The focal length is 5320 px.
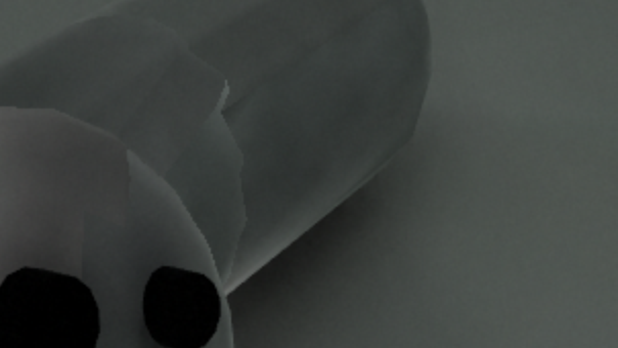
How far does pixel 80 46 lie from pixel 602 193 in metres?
0.09

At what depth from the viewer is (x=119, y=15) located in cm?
61.4

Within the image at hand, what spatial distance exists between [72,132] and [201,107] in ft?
0.12

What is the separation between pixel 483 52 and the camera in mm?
691

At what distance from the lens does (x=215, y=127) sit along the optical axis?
0.61 metres

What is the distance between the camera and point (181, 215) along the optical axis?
58.3 centimetres

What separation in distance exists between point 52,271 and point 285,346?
0.08m

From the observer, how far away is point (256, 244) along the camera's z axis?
2.033 ft

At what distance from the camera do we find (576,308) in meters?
0.65

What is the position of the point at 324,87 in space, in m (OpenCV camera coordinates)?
(0.002, -0.010, 0.628)

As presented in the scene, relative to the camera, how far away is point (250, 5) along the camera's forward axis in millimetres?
625

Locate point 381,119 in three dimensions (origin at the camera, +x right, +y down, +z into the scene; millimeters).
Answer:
(9, -7, 641)

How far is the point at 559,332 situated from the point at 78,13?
0.284 feet

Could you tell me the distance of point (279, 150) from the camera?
618 millimetres

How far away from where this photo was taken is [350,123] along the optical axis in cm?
63.4

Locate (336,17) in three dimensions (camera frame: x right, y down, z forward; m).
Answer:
(0.003, -0.019, 0.634)
